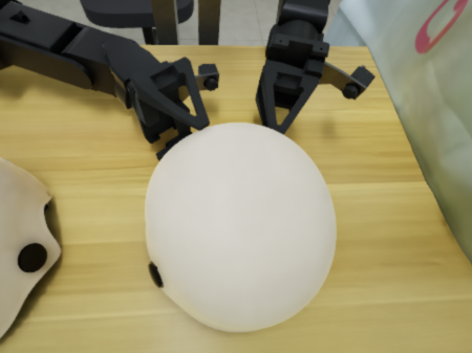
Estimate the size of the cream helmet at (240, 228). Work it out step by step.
Physical size ≈ 20.0 cm
Endpoints: (240, 122), (240, 331)
Size in the image = 331 − 122 = 209 px
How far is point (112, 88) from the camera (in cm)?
33.8
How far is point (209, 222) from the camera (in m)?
0.185
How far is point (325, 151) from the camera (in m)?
0.391
